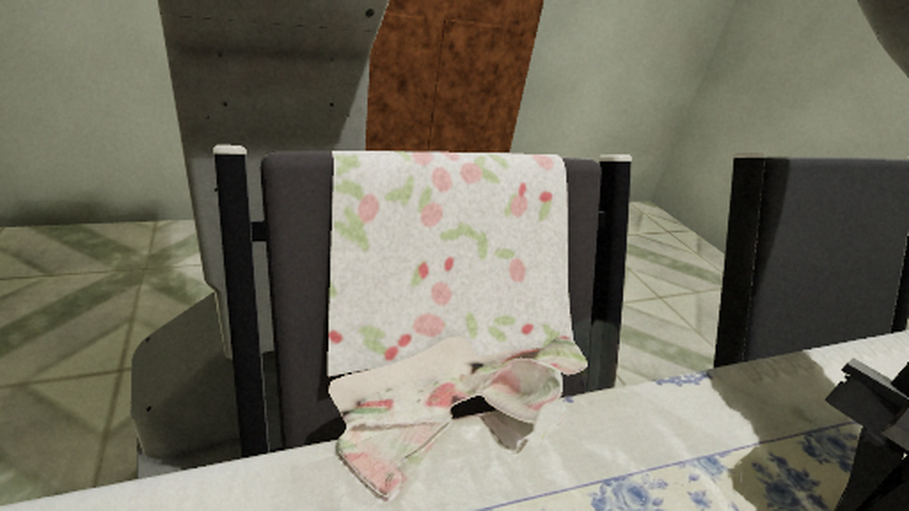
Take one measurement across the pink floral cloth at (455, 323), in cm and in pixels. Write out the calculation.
Physical span ≈ 22.6 cm
Edges: (328, 323), (571, 323)
Span in the image = 571 − 328 = 243 px
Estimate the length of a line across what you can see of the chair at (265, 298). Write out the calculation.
Physical span ≈ 7.5 cm
Edges: (227, 302), (329, 293)
Span in the image = √((329 − 227)² + (302 − 293)²) = 102 px
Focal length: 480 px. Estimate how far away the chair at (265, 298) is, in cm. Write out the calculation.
Depth = focal length × physical span / span in the image = 480 × 7.5 / 102 = 35.3 cm
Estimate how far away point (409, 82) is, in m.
1.94
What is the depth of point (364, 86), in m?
0.51
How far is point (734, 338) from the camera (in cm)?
59.1
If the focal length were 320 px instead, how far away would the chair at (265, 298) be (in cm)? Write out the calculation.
Depth = focal length × physical span / span in the image = 320 × 7.5 / 102 = 23.5 cm
